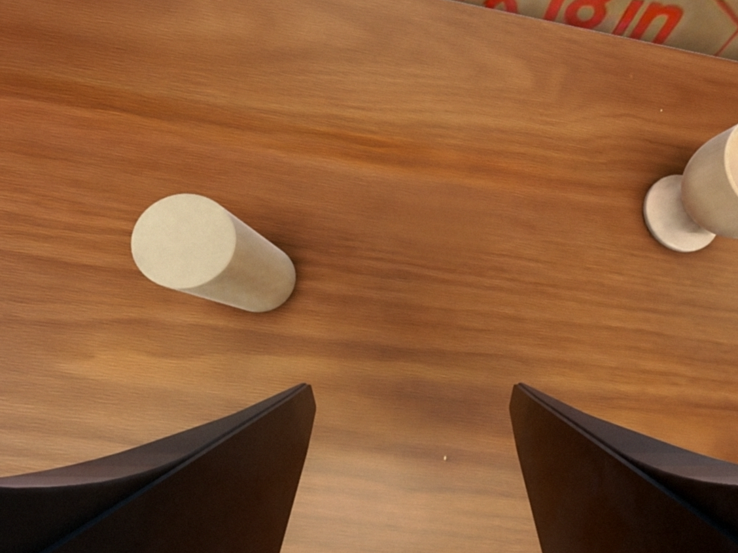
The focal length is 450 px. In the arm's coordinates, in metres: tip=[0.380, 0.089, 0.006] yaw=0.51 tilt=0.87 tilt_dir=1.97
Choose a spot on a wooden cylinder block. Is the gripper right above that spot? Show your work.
Wooden cylinder block: pixel (200, 237)
Going straight down, the gripper lands at: (393, 383)
Gap right in the image ≈ -0.067 m
Gap up in the image ≈ 0.048 m
Image right, in the arm's axes = (cos(yaw), sin(yaw)) = (cos(0.51), sin(0.51)) = (0.873, 0.488)
Image up, in the arm's axes = (-sin(yaw), cos(yaw)) = (-0.488, 0.873)
Move = gap right * image right + gap up * image up = -0.067 * (0.873, 0.488) + 0.048 * (-0.488, 0.873) = (-0.082, 0.009) m
Target = tip + move = (0.380, 0.089) + (-0.082, 0.009) = (0.298, 0.098) m
Distance to move = sqrt((-0.082)^2 + 0.009^2) = 0.082 m
Lined up (within 0.02 m)? 0.082 >= 0.02, so no
